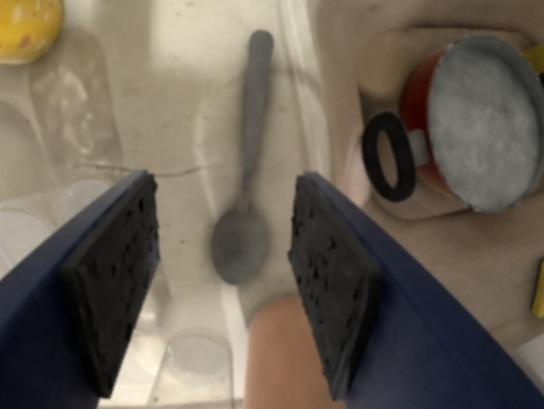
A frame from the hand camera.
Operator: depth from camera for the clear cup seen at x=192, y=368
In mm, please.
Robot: 211 mm
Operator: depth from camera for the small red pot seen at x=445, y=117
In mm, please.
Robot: 302 mm
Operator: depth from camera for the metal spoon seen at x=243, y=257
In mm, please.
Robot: 255 mm
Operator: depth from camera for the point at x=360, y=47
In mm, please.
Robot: 324 mm
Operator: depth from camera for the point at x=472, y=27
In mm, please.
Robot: 329 mm
